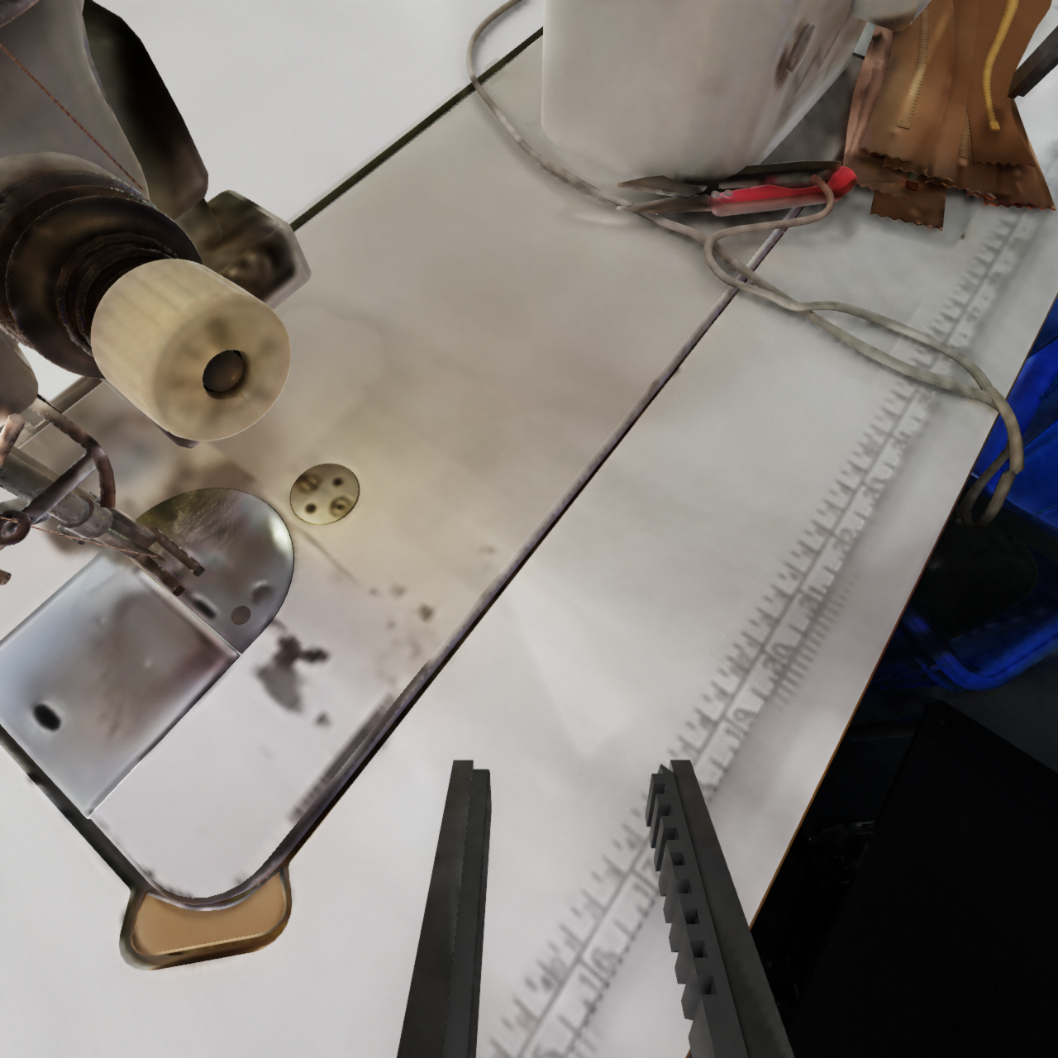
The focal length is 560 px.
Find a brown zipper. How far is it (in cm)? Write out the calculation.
Location: (907, 111)
Edge pixels: (886, 69), (949, 88)
Size in the image = √((949 - 886)² + (88 - 69)²) = 66 px
Real size ≈ 3.2 cm
Distance = focal length × real size / size in the image = 560 × 3.2 / 66 = 27.2 cm
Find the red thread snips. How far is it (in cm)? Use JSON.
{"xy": [781, 187], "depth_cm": 25.1}
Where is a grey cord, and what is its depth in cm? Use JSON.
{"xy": [1016, 449], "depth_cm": 19.9}
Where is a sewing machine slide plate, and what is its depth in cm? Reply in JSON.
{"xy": [149, 669], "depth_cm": 17.5}
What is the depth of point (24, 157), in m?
0.068
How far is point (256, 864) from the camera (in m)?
0.154
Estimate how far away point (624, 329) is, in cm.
23.0
